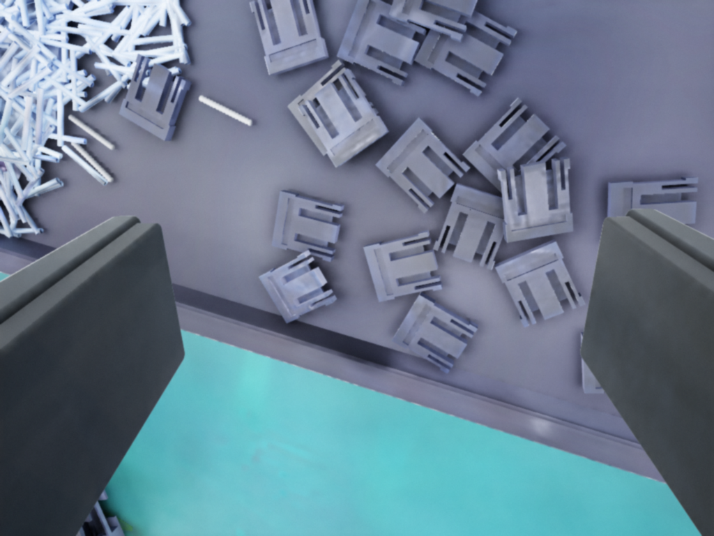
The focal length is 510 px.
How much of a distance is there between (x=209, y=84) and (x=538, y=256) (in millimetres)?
115

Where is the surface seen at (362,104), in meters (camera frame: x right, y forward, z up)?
(0.001, 0.144, 0.046)

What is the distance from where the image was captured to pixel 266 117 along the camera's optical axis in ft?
0.52

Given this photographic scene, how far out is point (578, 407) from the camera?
0.16 meters

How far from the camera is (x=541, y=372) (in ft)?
0.52

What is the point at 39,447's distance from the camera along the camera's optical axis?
0.147ft

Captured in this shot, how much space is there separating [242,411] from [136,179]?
0.10m

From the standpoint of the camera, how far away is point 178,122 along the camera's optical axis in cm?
16.7

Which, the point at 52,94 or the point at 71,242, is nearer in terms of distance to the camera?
the point at 71,242

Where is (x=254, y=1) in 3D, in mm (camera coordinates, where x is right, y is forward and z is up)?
(-30, 147, 78)

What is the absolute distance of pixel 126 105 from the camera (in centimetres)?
16.6

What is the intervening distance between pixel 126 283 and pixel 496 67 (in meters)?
0.12

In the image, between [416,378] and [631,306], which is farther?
[416,378]

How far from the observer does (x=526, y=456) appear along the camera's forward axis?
0.18 m

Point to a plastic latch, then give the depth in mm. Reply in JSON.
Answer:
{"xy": [348, 137], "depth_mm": 148}

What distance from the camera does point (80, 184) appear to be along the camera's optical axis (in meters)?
0.18

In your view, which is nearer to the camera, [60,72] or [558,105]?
[558,105]

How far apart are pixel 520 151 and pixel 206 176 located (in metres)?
0.10
